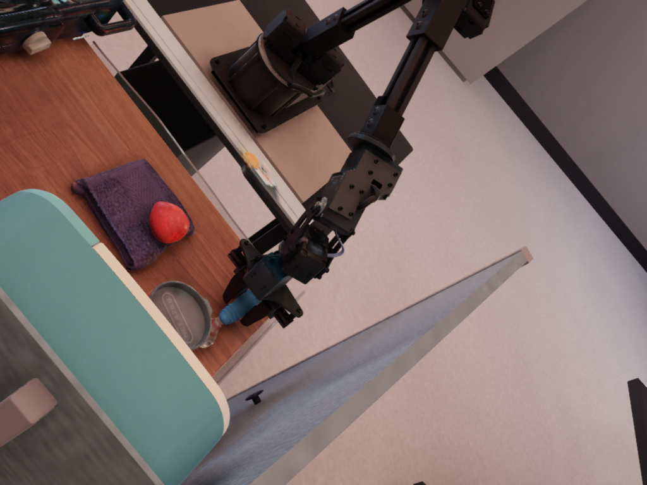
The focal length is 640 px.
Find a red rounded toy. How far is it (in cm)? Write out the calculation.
Position in the image: (169, 215)
Edges: (149, 217), (188, 230)
Span in pixels = sqrt((188 - 149)**2 + (230 - 217)**2) = 41 px
True span ~ 4.1 cm
Distance = focal length * true span / span in pixels = 640 * 4.1 / 41 = 64.0 cm
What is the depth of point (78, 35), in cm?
75.0
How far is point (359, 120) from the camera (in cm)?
116.4
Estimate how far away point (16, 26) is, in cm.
63.9
